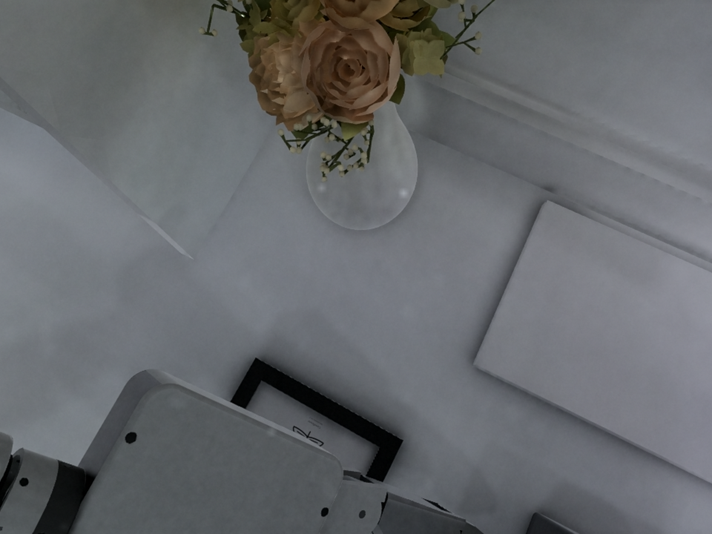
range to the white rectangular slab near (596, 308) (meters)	0.504
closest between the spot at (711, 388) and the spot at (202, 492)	spot at (202, 492)
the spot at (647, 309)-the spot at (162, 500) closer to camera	spot at (162, 500)
